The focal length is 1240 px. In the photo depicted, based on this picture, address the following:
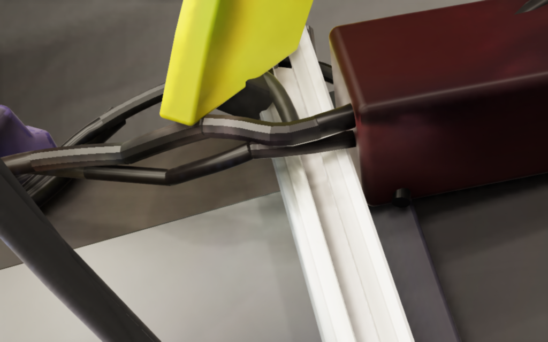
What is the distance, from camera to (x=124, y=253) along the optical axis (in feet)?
1.429

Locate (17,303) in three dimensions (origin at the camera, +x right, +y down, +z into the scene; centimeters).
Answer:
(-8.9, 4.6, 43.0)

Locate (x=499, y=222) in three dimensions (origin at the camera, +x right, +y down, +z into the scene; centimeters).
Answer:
(7.7, 1.7, 42.3)

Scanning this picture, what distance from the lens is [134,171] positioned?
1.415ft

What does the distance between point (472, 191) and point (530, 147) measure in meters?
0.031

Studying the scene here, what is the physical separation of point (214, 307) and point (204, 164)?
47mm

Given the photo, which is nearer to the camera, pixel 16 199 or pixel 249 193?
pixel 16 199

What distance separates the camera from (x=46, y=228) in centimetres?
16.8

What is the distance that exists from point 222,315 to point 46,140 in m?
0.268

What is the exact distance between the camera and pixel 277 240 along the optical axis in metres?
0.424

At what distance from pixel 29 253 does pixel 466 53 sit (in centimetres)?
26.2

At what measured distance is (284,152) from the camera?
0.400 m

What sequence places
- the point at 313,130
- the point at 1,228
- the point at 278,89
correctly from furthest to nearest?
the point at 278,89 > the point at 313,130 > the point at 1,228

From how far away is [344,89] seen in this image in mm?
409

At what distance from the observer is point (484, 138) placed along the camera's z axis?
406 mm

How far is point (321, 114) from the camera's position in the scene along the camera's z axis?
1.300 feet

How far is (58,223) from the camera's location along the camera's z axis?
0.470 meters

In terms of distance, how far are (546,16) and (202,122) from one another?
0.120 m

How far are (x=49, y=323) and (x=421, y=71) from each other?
0.151 m

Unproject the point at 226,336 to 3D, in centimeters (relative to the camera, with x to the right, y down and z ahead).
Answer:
(-1.5, 5.4, 40.0)

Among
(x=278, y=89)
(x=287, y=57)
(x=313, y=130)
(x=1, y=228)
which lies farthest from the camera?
(x=287, y=57)

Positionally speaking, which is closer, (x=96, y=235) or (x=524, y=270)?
(x=524, y=270)
